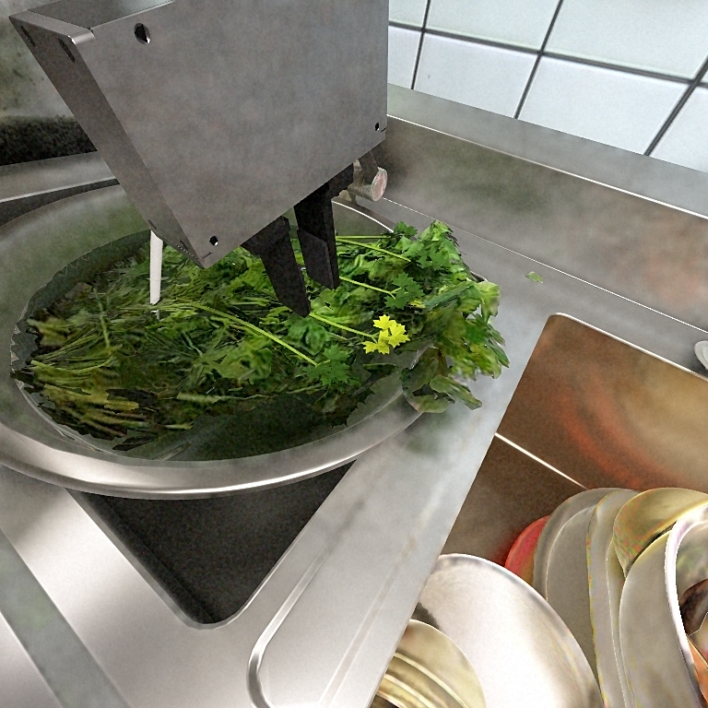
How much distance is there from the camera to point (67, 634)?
150mm

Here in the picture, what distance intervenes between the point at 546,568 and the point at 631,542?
0.276ft

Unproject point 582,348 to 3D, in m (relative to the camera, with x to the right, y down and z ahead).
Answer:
(0.264, -0.006, 0.392)

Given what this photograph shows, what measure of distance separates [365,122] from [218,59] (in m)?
0.09

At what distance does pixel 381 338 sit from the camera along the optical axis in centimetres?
25.7

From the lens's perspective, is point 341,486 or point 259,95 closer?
point 259,95

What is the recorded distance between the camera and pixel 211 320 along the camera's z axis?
1.065 feet

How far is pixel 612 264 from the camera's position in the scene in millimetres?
399

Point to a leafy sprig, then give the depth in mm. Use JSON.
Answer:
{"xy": [391, 325], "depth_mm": 267}

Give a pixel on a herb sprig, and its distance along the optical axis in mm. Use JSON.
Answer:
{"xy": [409, 294], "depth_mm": 281}

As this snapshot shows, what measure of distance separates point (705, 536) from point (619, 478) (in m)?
0.14

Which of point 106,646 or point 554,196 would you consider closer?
point 106,646

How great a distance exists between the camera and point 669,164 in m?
0.35

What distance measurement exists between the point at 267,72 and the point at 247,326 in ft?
0.65

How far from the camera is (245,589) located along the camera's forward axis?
14.11 inches

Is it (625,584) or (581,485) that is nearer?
(625,584)

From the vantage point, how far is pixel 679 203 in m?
0.34

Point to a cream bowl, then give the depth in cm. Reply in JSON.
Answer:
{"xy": [643, 513], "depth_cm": 30.1}

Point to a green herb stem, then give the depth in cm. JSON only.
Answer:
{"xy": [336, 359], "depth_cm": 25.6}

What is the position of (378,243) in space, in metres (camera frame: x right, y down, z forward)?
(0.025, -0.111, 0.341)

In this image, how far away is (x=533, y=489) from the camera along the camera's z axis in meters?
0.48
